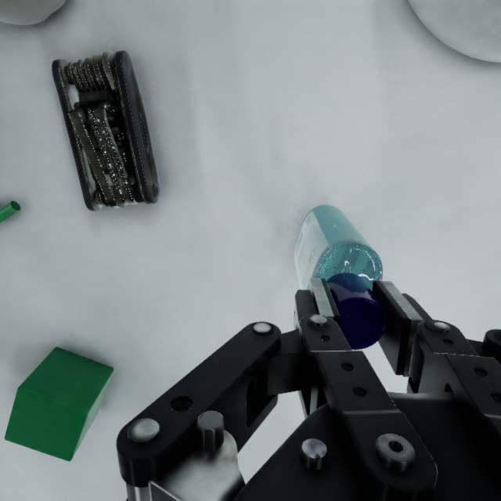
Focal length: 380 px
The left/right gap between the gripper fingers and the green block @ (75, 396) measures 16.6 centimeters left.
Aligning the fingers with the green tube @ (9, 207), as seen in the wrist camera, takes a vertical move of 2.0 centimeters up.
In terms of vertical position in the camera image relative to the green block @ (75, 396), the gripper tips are further up.
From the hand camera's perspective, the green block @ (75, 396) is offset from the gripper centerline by 10.6 centimeters down.
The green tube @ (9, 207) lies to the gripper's left.
